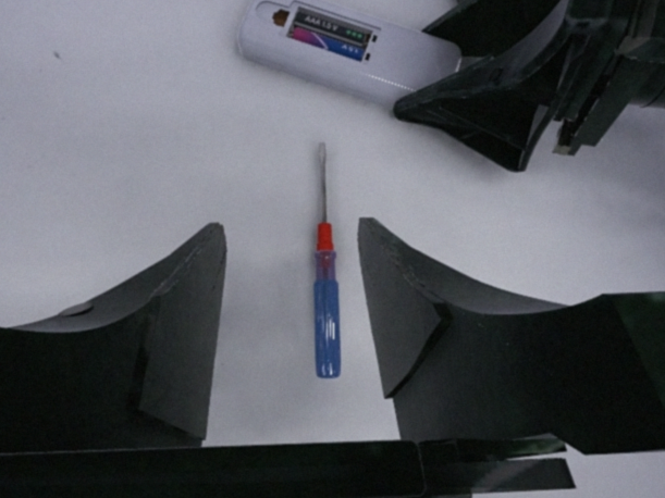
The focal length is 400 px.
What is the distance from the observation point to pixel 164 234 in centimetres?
22.8

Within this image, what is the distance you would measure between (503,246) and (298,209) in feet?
0.401

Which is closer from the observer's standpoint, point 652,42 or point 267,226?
point 652,42

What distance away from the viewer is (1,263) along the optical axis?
0.713 ft

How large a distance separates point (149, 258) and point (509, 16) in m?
0.235

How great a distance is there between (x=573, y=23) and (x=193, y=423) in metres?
0.166

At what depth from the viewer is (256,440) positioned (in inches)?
8.39

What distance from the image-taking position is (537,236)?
0.805ft

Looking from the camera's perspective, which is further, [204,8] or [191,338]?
[204,8]

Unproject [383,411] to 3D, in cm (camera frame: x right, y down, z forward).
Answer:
(2.7, 8.9, 22.1)

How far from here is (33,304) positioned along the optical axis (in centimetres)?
21.5

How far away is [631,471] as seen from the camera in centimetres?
22.7

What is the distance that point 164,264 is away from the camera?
0.102m

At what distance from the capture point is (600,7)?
0.430ft

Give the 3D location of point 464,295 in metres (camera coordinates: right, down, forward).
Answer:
(0.025, 0.009, 0.079)

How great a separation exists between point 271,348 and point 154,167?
128 millimetres

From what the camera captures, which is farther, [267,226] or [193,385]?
[267,226]

